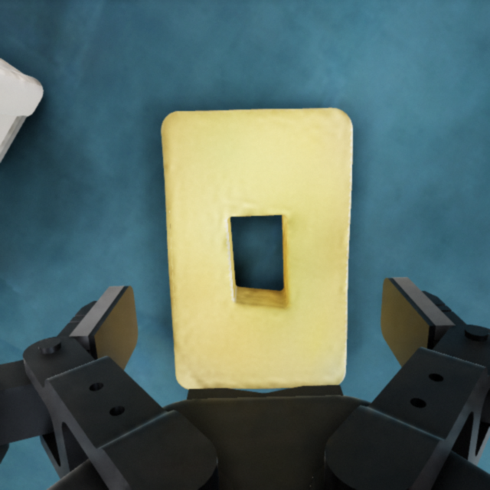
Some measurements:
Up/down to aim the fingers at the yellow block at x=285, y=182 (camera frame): Up.
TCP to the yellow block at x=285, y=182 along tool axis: 2 centimeters.
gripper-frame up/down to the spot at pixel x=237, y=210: 3 centimeters up.
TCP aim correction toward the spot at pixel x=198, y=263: 2 centimeters left; 1 centimeter up.
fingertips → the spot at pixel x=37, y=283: 11 centimeters.
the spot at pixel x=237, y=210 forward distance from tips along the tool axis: 2 centimeters.
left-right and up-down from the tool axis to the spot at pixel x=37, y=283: Move 10 centimeters left and 1 centimeter down.
